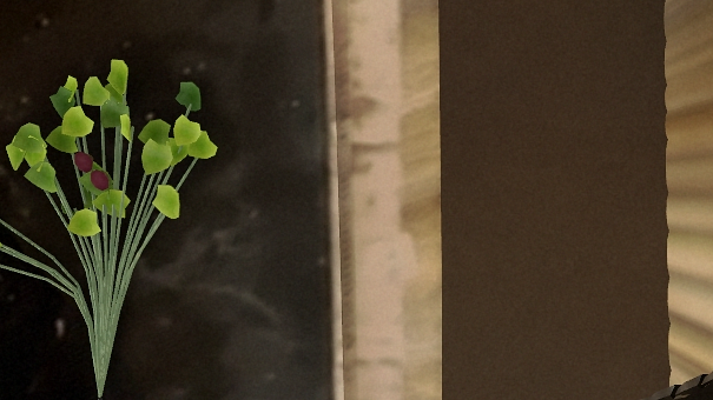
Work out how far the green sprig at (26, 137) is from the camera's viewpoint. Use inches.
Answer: Somewhere near 9.5 inches.
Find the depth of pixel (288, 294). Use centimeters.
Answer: Looks like 25.2 centimeters.
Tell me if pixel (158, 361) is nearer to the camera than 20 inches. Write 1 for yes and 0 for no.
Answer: 1
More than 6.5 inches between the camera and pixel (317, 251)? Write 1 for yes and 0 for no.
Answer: 1
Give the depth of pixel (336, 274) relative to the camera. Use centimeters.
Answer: I'd estimate 25.2 centimeters.
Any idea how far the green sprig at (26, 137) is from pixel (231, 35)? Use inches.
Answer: I'd say 2.4 inches.
